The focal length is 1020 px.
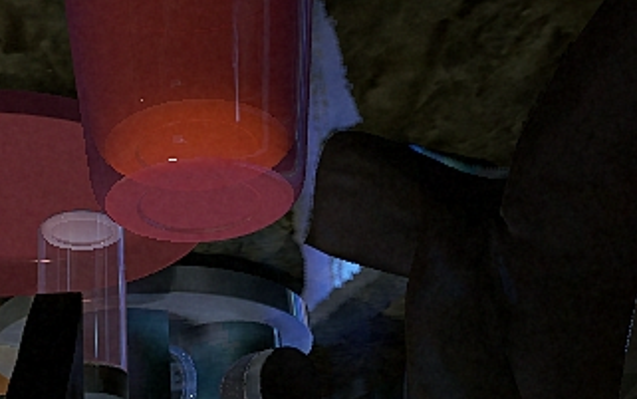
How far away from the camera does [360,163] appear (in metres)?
0.461

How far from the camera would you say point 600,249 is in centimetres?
46.5

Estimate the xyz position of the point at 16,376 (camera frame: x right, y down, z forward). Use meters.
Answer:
(-0.038, 0.022, 0.124)

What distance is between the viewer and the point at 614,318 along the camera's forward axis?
1.561 ft

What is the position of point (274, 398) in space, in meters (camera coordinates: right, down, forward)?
(-0.024, 0.105, 0.539)

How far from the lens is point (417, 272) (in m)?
0.487

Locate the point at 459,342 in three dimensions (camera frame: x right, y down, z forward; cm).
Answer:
(6.5, 6.8, 49.1)

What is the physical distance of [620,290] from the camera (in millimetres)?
472

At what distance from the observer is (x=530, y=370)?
0.492 metres

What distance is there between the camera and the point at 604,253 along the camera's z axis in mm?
466

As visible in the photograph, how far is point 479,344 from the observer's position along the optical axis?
0.480 m

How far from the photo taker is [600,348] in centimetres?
48.0
